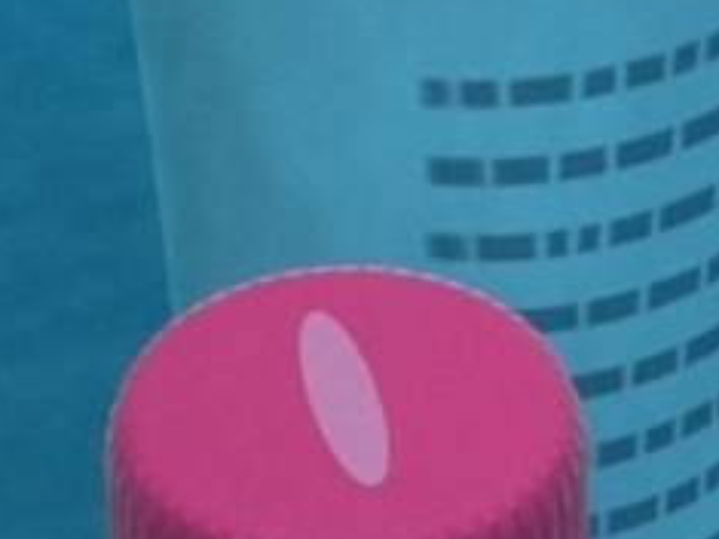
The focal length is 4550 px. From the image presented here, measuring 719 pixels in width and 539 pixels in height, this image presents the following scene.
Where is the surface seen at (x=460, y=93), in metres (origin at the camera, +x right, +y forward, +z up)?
(0.008, 0.370, 0.014)

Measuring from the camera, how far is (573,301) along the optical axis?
15.22 inches

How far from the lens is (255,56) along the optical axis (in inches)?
14.79

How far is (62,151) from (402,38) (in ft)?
0.66

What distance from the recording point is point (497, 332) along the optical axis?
0.30m

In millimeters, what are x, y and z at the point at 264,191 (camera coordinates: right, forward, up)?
(-8, 386, 7)

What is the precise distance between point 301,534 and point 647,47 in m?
0.10

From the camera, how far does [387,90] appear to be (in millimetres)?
371

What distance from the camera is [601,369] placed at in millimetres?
393

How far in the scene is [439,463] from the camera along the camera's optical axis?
288 millimetres

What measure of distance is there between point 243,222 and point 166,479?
10.5 centimetres

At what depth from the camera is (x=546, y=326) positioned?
0.39m

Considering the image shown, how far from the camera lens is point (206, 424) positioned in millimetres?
291

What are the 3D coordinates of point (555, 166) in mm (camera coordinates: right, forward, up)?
(16, 376, 8)

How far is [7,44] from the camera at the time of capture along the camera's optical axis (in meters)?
0.58
